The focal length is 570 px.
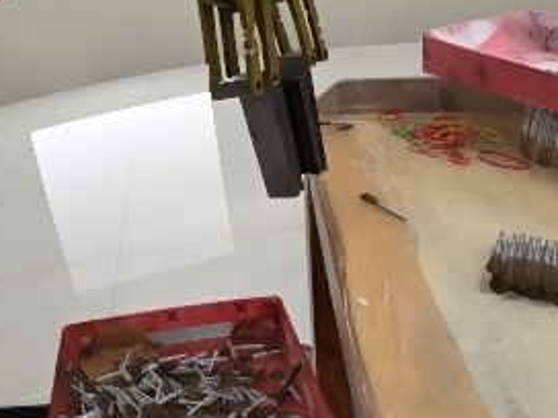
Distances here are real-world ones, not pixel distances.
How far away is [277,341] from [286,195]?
0.279 meters

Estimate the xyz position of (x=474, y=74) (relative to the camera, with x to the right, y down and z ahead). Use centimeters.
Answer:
(17.1, -12.4, 48.2)

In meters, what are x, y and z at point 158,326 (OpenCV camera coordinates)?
(-0.127, 0.119, 0.578)

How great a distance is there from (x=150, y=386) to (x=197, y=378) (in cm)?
4.6

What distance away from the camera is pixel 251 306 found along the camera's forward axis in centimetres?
59.4

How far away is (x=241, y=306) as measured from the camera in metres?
0.592

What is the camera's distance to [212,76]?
1.060 feet

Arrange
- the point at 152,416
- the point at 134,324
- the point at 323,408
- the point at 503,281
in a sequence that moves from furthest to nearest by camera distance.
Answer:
1. the point at 134,324
2. the point at 152,416
3. the point at 323,408
4. the point at 503,281

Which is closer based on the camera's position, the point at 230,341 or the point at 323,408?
the point at 323,408

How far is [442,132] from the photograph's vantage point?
1.659 feet

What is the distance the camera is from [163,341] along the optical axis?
579 mm

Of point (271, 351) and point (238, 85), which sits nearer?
point (238, 85)

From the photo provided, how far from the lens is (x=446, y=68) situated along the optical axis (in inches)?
19.99

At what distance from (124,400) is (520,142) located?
0.430 m

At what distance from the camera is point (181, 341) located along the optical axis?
58.2 cm

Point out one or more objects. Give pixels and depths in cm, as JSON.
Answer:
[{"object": "red box", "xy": [269, 318], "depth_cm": 59.7}]

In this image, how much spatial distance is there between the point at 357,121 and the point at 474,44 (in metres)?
0.163

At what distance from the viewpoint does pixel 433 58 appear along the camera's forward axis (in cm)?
51.6
